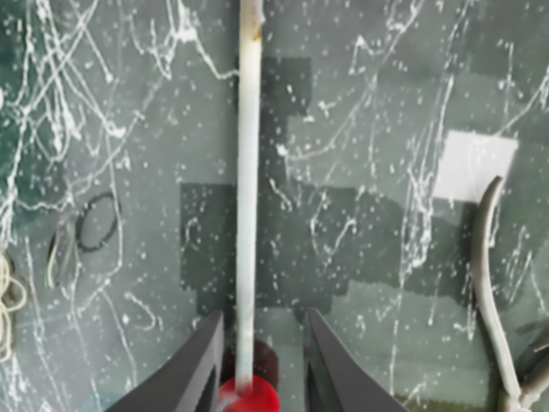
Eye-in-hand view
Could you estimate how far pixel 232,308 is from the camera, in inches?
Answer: 4.6 in.
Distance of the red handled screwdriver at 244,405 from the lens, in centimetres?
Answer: 11.0 cm.
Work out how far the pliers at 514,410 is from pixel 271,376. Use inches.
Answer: 3.1 in.
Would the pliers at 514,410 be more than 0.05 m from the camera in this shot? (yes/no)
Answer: Yes.
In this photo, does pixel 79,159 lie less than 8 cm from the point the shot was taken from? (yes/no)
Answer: No.
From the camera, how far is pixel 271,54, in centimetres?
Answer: 9.5 cm.
